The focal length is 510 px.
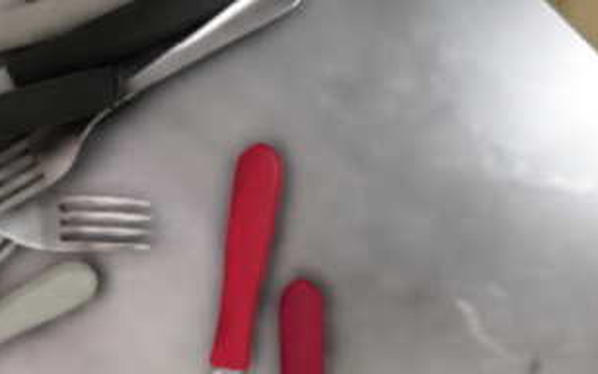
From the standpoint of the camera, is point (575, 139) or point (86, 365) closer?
point (575, 139)

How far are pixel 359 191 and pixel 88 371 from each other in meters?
0.15

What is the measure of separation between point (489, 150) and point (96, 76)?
16.4cm

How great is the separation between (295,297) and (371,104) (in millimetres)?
89

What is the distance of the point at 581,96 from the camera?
0.21 m

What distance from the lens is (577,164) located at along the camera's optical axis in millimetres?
207

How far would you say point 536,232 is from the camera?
210mm

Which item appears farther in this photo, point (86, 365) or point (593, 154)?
point (86, 365)

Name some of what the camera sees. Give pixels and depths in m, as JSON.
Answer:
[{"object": "steel fork", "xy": [67, 135], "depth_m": 0.230}, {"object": "red handled knife", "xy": [300, 318], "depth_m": 0.216}]

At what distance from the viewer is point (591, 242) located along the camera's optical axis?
206 mm

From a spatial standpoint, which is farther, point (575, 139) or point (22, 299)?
point (22, 299)

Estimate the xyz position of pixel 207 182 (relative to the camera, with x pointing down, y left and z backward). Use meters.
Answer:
(-0.002, 0.039, -0.231)

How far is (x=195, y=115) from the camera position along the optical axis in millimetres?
231

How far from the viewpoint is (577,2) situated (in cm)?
103.1

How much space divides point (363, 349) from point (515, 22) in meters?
0.16

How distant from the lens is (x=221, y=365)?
0.22 meters

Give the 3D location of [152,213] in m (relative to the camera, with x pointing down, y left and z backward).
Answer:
(0.012, 0.063, -0.234)

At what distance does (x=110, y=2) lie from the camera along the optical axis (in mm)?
229
